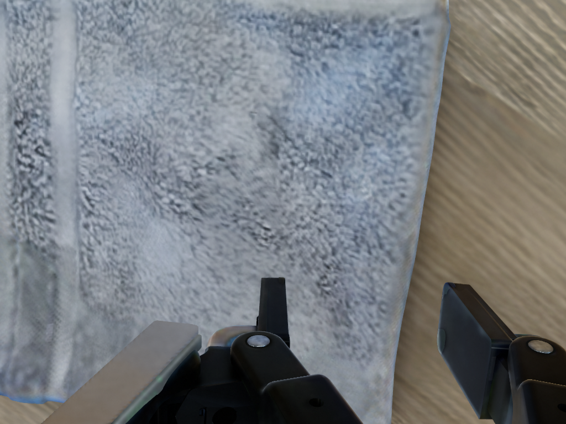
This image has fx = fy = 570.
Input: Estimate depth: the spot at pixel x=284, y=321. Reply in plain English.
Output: It's 13.8 cm away.
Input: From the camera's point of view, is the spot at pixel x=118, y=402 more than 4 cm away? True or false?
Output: true
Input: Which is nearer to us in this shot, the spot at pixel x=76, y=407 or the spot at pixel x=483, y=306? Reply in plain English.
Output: It looks like the spot at pixel x=76, y=407 is nearer.
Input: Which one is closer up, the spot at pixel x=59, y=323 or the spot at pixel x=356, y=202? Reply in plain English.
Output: The spot at pixel x=356, y=202.
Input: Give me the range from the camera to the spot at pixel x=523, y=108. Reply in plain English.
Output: 20.2 cm, roughly.
